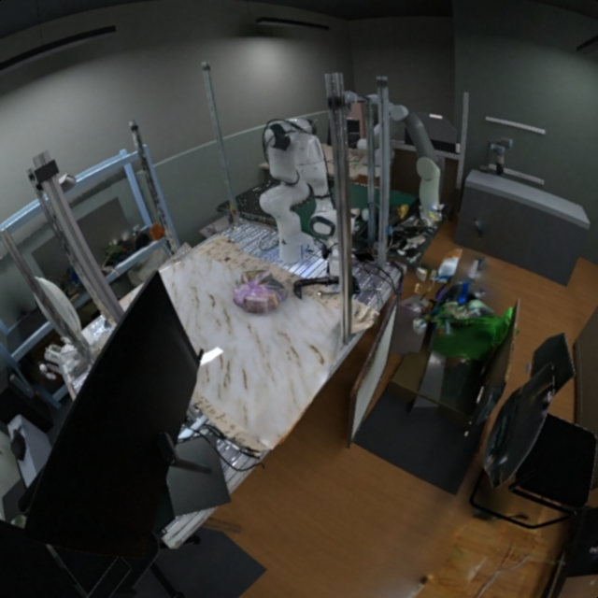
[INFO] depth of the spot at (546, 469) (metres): 0.74
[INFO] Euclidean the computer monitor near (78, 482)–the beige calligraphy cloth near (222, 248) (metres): 1.50
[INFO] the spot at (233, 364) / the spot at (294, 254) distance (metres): 0.65
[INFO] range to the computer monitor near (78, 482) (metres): 0.30
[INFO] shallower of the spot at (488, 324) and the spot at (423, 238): spot at (488, 324)
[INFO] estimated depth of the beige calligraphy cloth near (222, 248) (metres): 1.67
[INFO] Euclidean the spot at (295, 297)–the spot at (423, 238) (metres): 0.91
